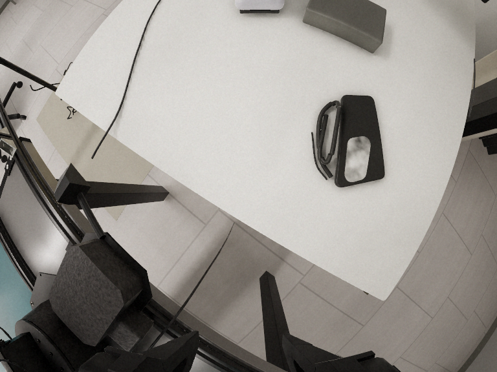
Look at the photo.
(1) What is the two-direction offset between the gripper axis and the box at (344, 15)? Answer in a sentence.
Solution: That's 5.5 inches right and 14.6 inches up.
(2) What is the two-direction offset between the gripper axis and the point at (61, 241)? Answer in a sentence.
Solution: That's 11.1 inches left and 2.0 inches up.
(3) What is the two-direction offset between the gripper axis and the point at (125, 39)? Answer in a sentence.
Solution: That's 7.6 inches left and 14.7 inches up.
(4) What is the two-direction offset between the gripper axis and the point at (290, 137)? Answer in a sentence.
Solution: That's 2.2 inches right and 7.7 inches up.
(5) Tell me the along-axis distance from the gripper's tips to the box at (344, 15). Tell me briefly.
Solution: Estimated 1.9 inches.
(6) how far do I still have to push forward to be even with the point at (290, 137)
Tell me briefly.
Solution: Roughly 4.2 inches.
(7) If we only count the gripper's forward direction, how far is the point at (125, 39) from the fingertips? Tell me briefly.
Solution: Close to 3.5 inches.
